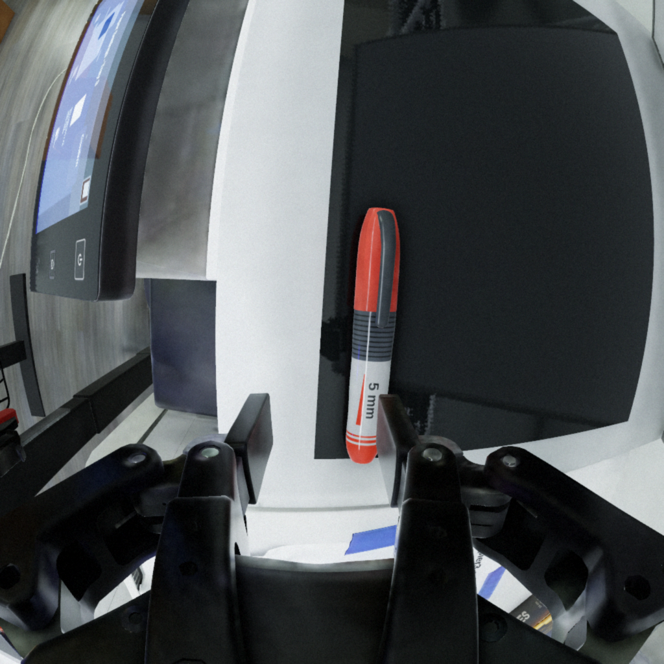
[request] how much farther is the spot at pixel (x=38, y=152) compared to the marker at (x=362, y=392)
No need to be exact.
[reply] 0.73 meters
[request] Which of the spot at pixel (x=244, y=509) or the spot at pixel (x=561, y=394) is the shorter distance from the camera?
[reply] the spot at pixel (x=244, y=509)
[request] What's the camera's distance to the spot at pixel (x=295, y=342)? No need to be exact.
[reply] 0.18 meters
